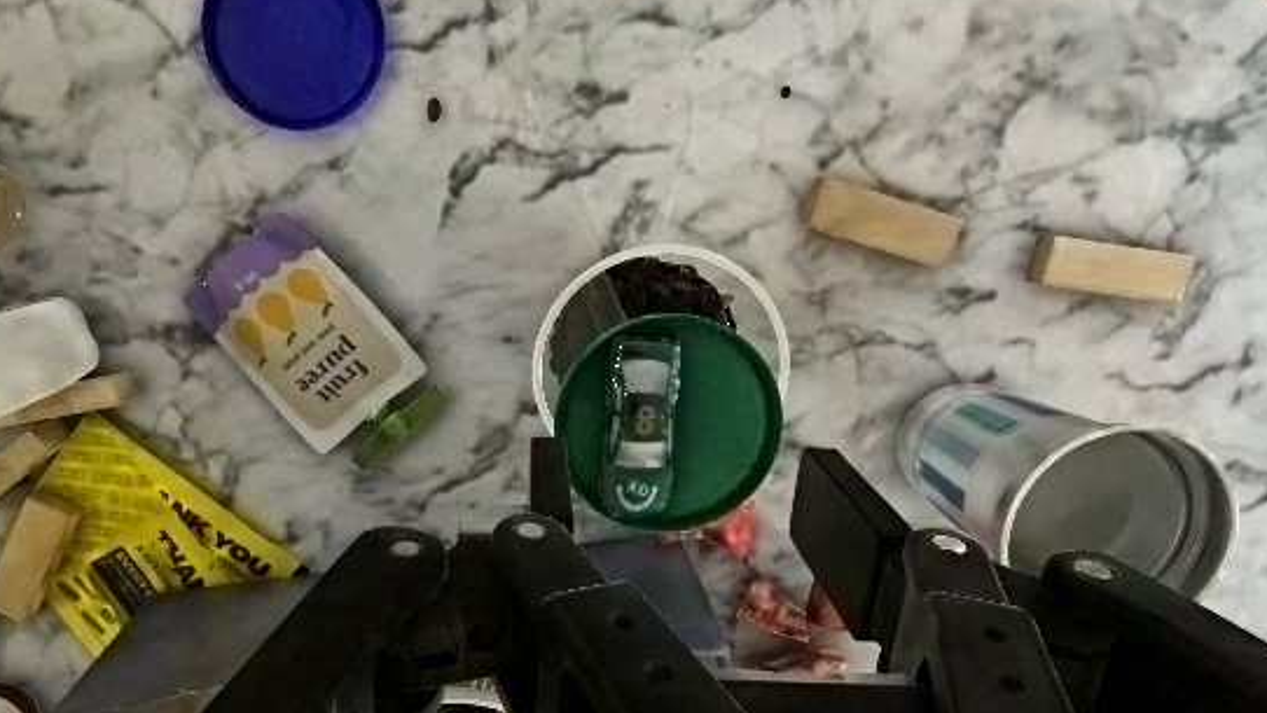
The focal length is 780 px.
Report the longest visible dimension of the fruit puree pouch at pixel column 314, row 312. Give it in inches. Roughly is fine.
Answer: 4 in
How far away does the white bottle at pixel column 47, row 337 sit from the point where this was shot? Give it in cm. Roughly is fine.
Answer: 36 cm
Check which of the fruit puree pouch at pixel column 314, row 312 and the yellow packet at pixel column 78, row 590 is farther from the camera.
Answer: the yellow packet
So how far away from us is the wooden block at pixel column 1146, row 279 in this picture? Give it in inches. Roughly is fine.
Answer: 16 in
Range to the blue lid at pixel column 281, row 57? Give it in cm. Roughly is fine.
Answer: 38 cm
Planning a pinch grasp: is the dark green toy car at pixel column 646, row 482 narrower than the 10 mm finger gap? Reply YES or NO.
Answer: NO
